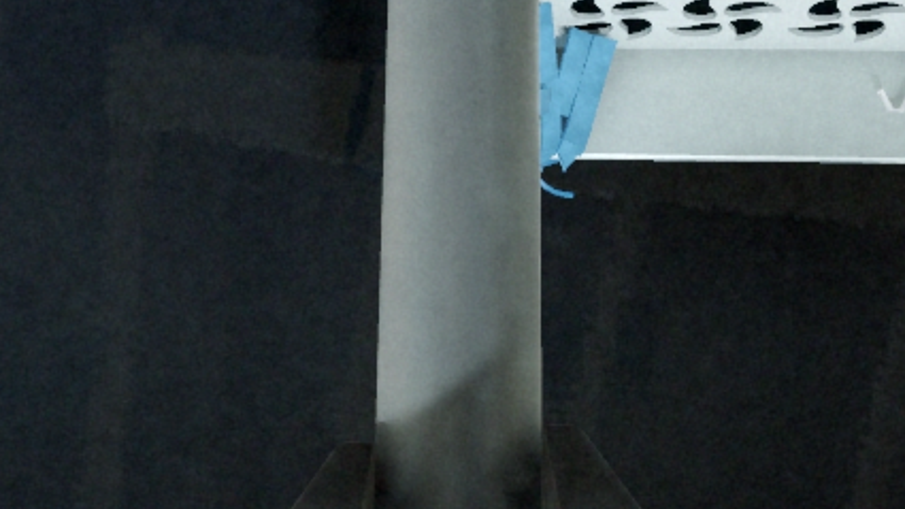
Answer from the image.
distance from fingertips to the white perforated tray located at x=882, y=73 (m):
0.23
